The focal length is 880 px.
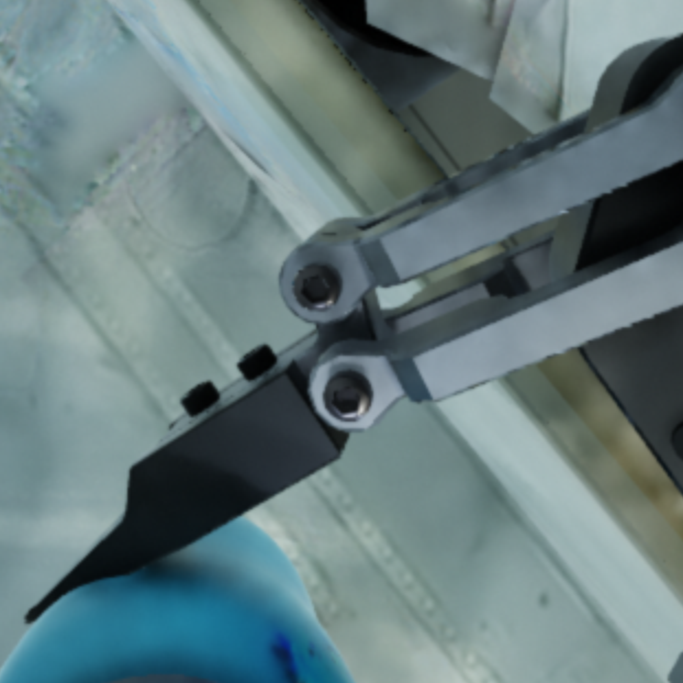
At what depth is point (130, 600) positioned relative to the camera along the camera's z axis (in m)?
0.116

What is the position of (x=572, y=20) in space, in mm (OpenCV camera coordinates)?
(136, -194, 525)

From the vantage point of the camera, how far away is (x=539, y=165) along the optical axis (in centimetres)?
9.1

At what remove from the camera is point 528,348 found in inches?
3.78

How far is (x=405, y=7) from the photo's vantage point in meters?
0.499

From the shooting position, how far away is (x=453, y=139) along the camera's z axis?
38.87 inches

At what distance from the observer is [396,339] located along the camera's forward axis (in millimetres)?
108

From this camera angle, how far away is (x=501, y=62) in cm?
51.1

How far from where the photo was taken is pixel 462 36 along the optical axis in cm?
51.1

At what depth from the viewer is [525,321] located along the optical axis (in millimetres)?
95
